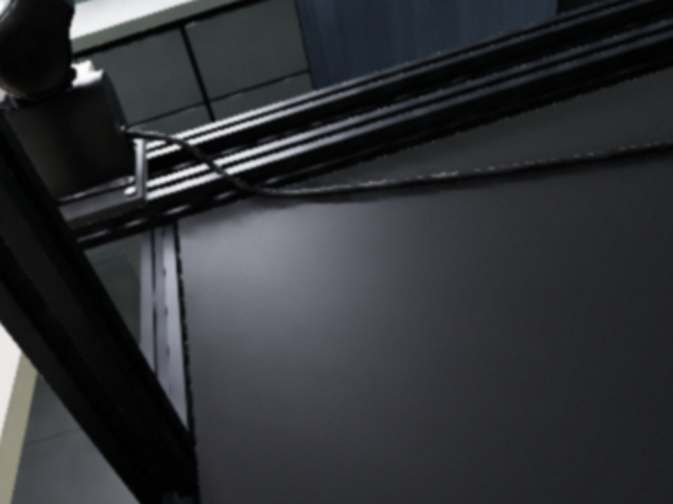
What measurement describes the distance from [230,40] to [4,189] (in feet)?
3.314

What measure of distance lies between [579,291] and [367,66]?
1.266m

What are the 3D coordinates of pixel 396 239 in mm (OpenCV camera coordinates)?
(39, -9, 407)

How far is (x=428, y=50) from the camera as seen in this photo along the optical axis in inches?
60.52

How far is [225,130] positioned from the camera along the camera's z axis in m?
0.523

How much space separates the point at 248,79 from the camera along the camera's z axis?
1146 mm

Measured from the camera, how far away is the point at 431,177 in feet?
1.451

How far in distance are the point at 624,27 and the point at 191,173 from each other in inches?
16.63

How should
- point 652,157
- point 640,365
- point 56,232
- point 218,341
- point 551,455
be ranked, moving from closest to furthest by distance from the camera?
point 56,232
point 551,455
point 640,365
point 218,341
point 652,157

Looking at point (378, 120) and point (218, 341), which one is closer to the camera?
point (218, 341)

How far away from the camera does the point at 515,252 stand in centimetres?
38.0

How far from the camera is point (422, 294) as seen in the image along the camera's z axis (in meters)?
0.365

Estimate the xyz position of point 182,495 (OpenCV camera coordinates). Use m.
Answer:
(-0.080, 0.124, 0.289)

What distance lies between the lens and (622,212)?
15.43 inches

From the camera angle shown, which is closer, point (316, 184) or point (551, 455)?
point (551, 455)

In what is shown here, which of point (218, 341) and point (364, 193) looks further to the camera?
point (364, 193)

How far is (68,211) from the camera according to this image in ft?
1.465

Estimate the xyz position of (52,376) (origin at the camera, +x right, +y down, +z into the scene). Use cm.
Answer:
(-11.3, 5.0, 21.7)

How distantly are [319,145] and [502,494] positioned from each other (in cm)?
29.4

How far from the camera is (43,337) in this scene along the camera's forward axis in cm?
20.5

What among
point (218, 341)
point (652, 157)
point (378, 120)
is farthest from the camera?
point (378, 120)

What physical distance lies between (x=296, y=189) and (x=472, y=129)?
155 millimetres

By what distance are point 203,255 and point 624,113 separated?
0.340 m
